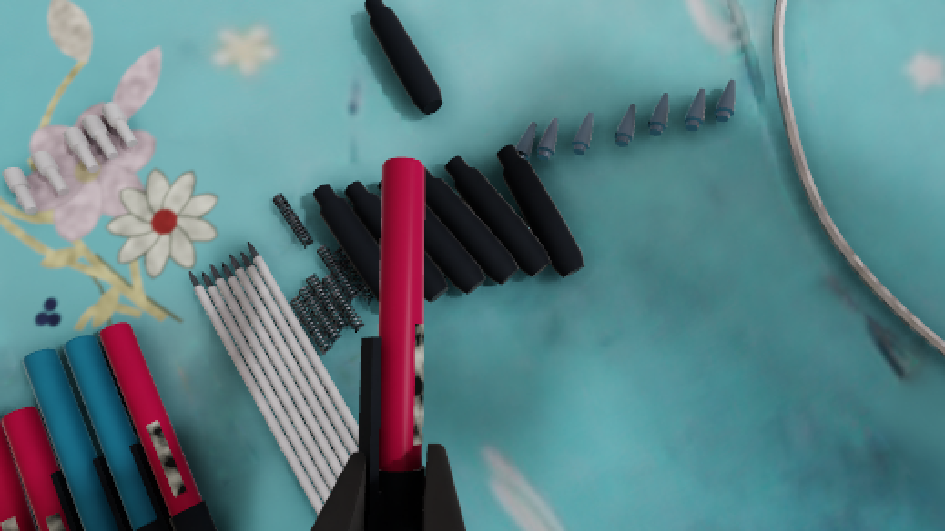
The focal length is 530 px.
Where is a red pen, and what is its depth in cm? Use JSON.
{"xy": [399, 475], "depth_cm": 10.6}
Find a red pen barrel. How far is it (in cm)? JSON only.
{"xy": [175, 499], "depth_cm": 16.8}
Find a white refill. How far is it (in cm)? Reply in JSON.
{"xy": [301, 337], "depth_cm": 18.4}
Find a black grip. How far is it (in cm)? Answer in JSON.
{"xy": [417, 73], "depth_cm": 19.2}
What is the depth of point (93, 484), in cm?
17.2
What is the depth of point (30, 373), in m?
0.178
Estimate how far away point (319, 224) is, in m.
0.196
